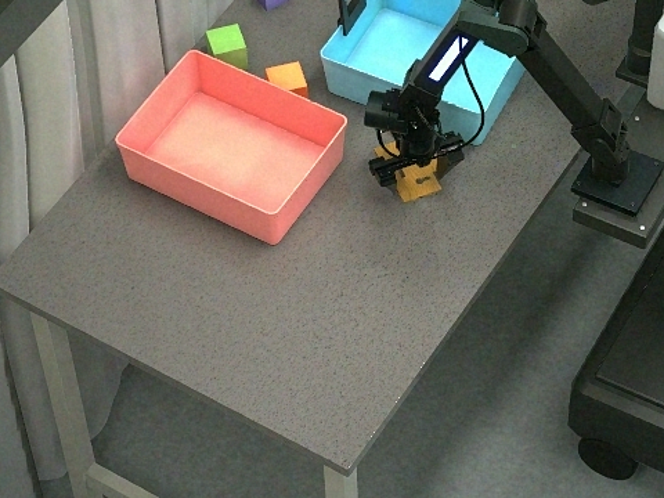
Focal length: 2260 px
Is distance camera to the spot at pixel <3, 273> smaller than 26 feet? yes
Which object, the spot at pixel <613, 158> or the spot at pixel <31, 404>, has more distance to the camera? In this photo, of the spot at pixel <613, 158> and the spot at pixel <31, 404>, the more distant one is the spot at pixel <31, 404>.
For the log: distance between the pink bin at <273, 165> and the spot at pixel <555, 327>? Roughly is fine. The distance separating the pink bin at <273, 165> and the spot at pixel <555, 327> is roughly 3 feet.
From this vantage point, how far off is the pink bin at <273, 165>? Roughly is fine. Seen from the camera, the pink bin at <273, 165> lies at a depth of 13 feet.
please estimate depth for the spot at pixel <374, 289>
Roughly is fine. The distance from the camera to the spot at pixel <374, 289> is 13 feet.
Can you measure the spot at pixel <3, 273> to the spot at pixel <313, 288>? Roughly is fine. From the spot at pixel <3, 273> to the spot at pixel <313, 288> it is 2 feet.
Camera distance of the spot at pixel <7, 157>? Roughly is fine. From the lens, the spot at pixel <7, 157> is about 12 feet away.
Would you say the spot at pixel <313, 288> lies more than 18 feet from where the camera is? no
